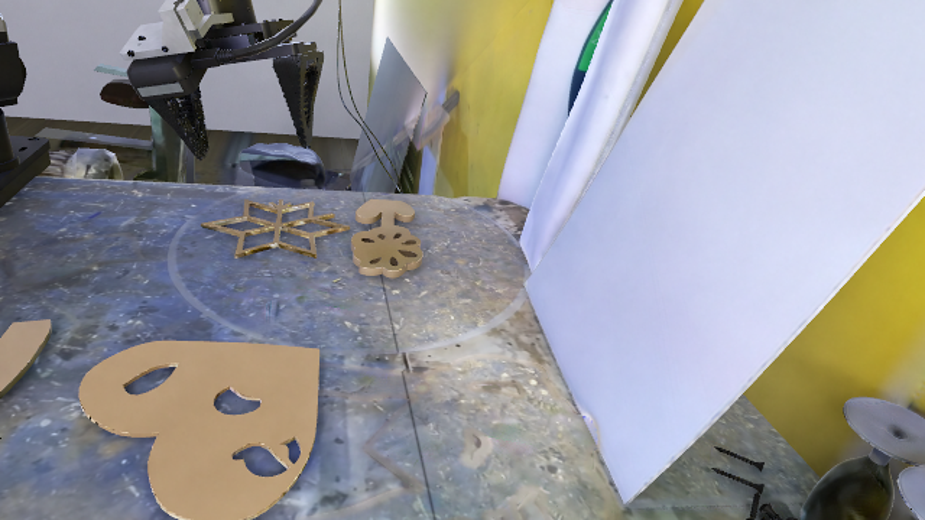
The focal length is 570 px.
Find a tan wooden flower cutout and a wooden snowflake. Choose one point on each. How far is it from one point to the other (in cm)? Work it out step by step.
Tan wooden flower cutout: pixel (369, 253), depth: about 62.3 cm
Wooden snowflake: pixel (281, 207), depth: about 70.2 cm
Gap in the image plane: about 13.4 cm
Depth gap = 70.2 - 62.3 = 7.9 cm
Distance = sqrt(gap in the image plane^2 + depth gap^2) = sqrt(13.4^2 + 7.9^2) = 15.6 cm
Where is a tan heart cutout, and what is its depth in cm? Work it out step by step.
Pixel: (223, 490)
Opposite edges: (108, 430), (316, 430)
Size in pixels = 316 - 108 = 208 px
Physical size: about 13.3 cm
Depth = focal length * physical size / size in pixels = 570 * 13.3 / 208 = 36.4 cm
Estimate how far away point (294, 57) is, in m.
0.430
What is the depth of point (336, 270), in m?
0.600
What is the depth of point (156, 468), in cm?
35.6
